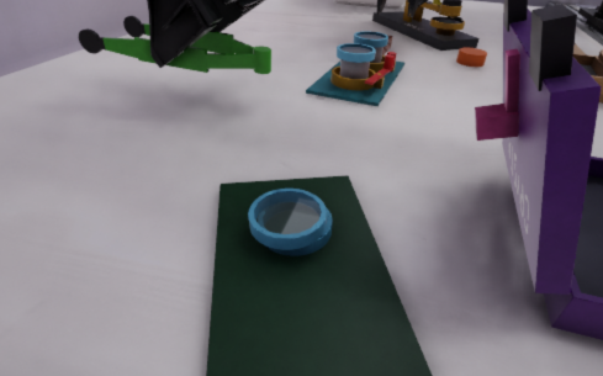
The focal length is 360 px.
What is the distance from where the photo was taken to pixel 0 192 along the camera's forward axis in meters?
0.235

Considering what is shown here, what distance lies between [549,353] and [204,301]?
0.500ft

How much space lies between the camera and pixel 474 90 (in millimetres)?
396

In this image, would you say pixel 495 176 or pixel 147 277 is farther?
pixel 495 176

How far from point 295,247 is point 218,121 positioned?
0.182 metres

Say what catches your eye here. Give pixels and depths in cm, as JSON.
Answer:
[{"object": "lorgnette", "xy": [374, 77], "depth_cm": 36.7}, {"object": "orange cylinder", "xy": [471, 54], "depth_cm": 45.7}]

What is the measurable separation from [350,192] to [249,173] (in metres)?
0.073

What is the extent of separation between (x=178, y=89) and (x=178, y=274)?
250 mm

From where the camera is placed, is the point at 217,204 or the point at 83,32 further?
the point at 83,32

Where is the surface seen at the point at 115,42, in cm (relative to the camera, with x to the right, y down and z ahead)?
(-16.1, -12.6, 33.2)

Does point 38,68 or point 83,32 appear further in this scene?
point 38,68

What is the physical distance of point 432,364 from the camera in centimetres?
14.2

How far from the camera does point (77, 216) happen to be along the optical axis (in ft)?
0.712

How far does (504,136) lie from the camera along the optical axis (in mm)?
175

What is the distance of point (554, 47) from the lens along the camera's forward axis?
109mm

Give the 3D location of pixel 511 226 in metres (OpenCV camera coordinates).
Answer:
(0.127, 0.023, 0.211)

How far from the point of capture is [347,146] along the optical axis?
0.289 m

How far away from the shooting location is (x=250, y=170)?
0.258m
